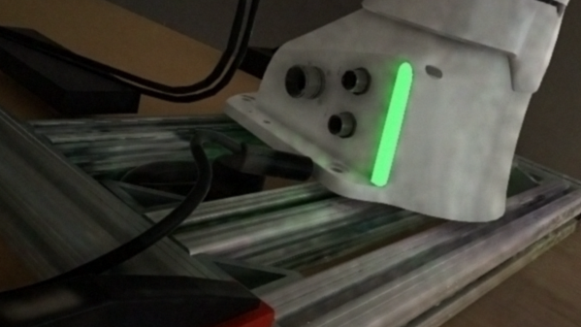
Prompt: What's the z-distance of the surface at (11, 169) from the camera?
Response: About 27.0 centimeters

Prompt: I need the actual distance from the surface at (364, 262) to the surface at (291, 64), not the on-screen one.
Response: About 17.9 centimeters

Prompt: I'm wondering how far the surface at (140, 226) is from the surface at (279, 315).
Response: About 7.9 centimeters

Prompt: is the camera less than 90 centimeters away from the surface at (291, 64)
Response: Yes

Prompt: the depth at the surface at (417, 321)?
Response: About 28.1 centimeters

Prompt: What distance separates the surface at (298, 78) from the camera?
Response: About 38.5 centimeters

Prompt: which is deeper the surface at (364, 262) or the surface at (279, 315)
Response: The surface at (364, 262)

